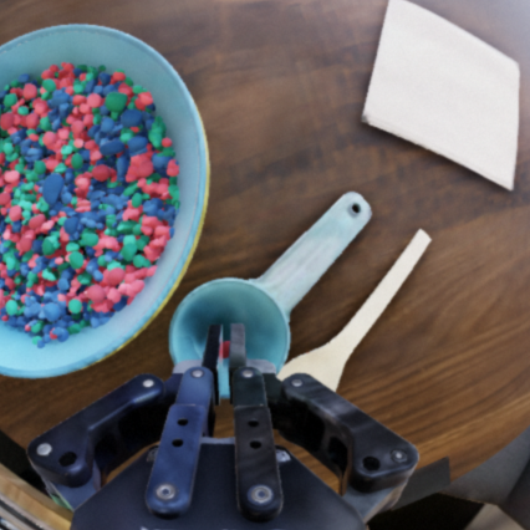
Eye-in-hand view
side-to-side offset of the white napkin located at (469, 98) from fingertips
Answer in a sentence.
It comes to 172 millimeters to the right.
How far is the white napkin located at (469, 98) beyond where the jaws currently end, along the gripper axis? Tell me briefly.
About 90 millimeters.
